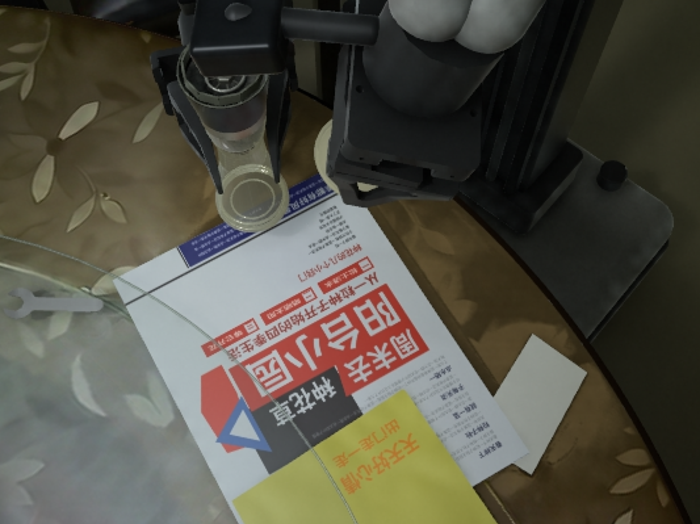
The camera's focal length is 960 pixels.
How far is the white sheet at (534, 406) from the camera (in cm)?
70.6
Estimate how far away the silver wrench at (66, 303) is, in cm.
76.8
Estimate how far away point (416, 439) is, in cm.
72.3
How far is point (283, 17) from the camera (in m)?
0.435
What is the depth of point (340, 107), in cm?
47.0
